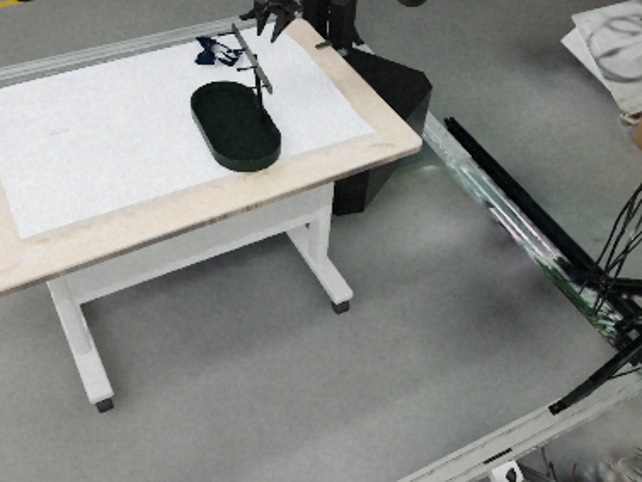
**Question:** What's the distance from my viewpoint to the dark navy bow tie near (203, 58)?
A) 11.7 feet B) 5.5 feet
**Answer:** B)

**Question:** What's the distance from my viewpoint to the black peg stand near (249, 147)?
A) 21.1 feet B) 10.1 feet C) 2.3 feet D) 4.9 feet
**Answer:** D)

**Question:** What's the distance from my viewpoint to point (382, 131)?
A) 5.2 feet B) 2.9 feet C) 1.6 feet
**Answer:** A)

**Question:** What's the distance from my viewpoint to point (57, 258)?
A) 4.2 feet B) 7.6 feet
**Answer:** A)

